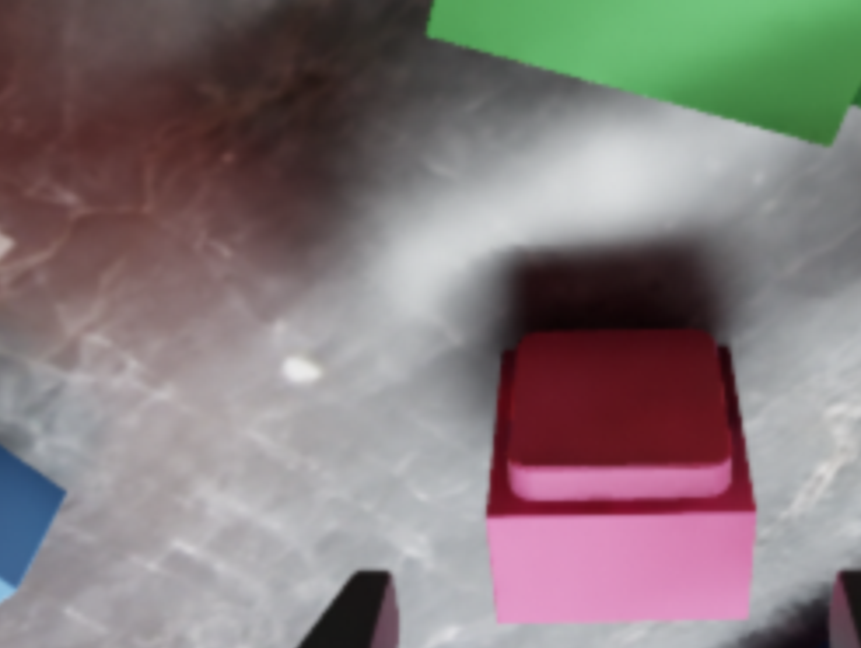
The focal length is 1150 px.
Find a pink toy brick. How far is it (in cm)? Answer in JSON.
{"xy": [666, 502], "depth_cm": 13.5}
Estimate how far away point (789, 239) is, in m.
0.15
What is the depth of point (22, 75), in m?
0.14
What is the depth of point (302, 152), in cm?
14.1
